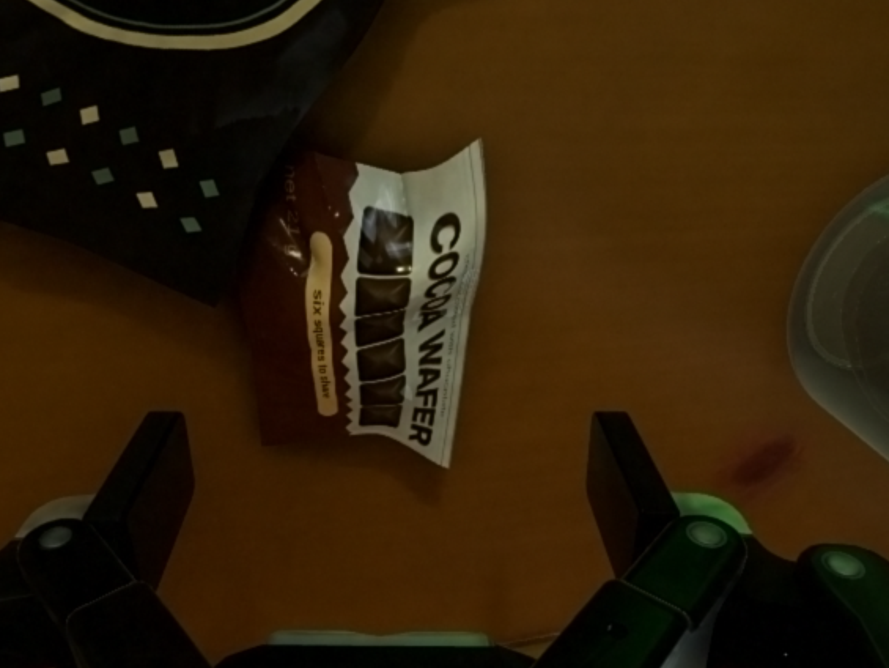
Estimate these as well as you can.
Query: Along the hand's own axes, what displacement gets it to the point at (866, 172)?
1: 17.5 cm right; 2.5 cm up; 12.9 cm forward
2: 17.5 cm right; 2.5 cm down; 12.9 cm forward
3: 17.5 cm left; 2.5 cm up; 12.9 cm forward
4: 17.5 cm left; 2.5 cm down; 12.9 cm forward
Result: 1
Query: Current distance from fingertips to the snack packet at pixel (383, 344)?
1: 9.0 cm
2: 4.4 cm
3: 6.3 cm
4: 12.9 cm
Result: 2
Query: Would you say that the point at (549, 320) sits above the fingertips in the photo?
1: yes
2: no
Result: 1
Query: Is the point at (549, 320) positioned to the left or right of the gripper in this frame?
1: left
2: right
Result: 2
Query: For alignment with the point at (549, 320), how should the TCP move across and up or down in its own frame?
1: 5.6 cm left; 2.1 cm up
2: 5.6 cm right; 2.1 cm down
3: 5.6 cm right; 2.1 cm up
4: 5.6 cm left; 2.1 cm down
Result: 2
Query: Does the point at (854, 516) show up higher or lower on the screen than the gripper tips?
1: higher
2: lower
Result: 2
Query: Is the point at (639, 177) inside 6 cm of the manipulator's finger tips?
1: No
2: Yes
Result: 1
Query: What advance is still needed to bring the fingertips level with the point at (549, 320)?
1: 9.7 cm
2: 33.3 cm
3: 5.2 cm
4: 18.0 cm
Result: 1
